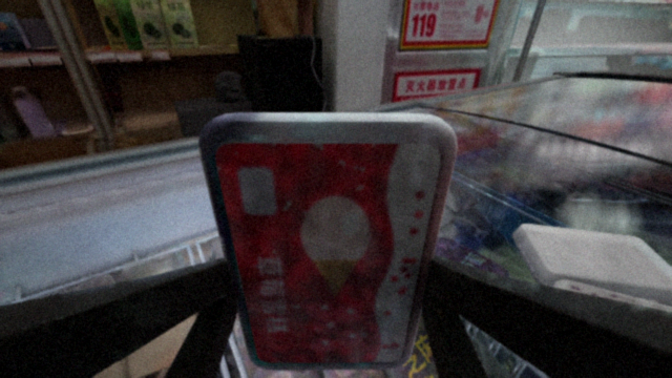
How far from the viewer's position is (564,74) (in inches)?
41.97

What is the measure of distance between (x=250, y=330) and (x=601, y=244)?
0.268 meters

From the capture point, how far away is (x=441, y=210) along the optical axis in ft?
0.244

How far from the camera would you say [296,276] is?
8.5cm

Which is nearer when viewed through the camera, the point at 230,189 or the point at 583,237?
the point at 230,189

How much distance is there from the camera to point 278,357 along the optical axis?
105 millimetres

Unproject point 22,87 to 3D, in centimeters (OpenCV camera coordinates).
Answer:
(-122.8, -39.7, 111.9)

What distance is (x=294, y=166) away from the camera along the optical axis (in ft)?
0.223

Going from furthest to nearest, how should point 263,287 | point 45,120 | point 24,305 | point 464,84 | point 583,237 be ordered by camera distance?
point 464,84 > point 45,120 > point 583,237 > point 263,287 > point 24,305

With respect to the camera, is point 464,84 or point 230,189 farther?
point 464,84

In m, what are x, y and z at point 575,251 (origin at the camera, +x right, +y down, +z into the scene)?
(0.181, 0.047, 0.216)

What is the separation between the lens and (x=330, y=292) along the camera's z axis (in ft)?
0.291

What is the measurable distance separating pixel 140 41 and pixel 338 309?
1.578 meters

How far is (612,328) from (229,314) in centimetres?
8.4

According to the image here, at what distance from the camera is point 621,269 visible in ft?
0.663

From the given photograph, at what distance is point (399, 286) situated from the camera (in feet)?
0.287

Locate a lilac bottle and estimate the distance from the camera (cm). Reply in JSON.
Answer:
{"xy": [35, 126], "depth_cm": 117.2}

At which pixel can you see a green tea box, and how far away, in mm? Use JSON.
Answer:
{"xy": [144, 8], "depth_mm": 1199}

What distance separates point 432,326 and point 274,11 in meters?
1.443
